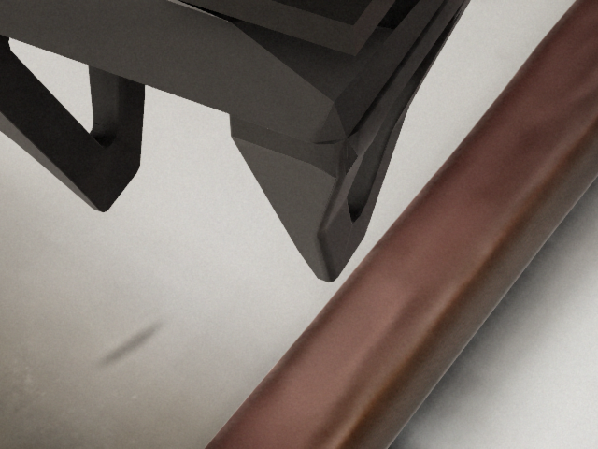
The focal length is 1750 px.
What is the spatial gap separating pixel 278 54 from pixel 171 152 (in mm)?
216

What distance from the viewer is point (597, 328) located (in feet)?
1.391

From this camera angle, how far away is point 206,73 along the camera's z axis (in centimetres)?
26.8

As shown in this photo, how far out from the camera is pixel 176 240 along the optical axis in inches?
17.82

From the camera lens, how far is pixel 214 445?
376 mm

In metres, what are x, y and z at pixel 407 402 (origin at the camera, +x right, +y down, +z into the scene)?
(0.025, 0.040, 0.396)

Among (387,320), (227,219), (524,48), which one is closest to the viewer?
(387,320)

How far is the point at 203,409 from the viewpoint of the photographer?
0.417m

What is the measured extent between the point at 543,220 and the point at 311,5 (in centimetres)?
19.3

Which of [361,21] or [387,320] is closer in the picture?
[361,21]

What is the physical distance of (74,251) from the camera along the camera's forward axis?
0.453 m

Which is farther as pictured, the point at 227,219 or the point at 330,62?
the point at 227,219

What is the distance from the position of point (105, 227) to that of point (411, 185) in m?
0.081

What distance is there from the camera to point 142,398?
0.420 metres

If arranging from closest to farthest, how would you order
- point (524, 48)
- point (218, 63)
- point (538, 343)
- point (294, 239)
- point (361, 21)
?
point (361, 21) → point (218, 63) → point (294, 239) → point (538, 343) → point (524, 48)

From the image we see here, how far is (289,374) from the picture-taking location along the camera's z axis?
387 mm

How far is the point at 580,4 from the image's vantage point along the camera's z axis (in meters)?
0.461

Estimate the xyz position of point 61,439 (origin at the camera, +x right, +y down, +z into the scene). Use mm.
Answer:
(-56, 51, 414)

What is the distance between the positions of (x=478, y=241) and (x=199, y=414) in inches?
3.07

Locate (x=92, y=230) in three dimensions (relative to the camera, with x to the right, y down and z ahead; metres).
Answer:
(-0.054, 0.002, 0.457)

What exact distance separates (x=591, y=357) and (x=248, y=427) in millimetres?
92

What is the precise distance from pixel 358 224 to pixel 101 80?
0.060 meters
